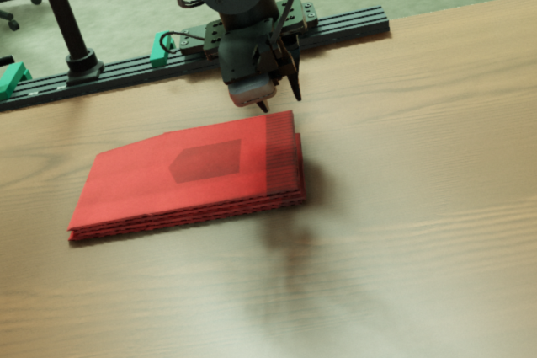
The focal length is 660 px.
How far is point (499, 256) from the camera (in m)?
0.56
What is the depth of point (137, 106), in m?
0.90
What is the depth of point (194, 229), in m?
0.65
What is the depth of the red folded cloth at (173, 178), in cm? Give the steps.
Real span: about 24.3 cm
Opposite edges: (80, 195), (302, 155)
Apparent span = sqrt((302 - 80)^2 + (195 - 155)^2) = 226 px
Distance from the camera = focal length * real span / apparent span = 660 * 24.3 / 226 = 71.0 cm
